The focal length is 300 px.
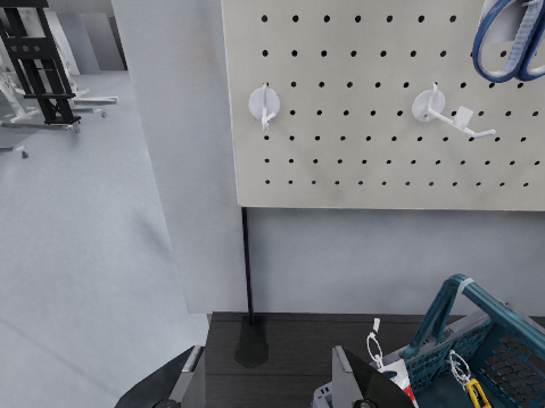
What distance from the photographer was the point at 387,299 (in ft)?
1.75

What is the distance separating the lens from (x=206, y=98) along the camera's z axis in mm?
349

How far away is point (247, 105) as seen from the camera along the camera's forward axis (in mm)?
321

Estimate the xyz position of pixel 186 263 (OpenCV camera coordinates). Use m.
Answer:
(-0.144, 0.098, 0.495)

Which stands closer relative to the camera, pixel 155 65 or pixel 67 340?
pixel 155 65

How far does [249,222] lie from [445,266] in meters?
0.33

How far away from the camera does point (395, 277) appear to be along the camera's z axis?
50.3cm

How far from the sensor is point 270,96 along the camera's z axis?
31.3 centimetres

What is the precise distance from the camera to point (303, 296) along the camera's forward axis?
0.53 meters

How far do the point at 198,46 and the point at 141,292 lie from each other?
1658 millimetres

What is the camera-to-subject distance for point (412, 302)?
0.54 m

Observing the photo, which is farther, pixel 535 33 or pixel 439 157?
pixel 439 157

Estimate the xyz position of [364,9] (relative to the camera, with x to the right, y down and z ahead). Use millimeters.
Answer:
(84, -178, 270)

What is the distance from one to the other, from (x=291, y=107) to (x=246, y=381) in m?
0.40

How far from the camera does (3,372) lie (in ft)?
4.32

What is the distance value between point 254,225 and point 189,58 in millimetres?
237

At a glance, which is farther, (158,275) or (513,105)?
(158,275)

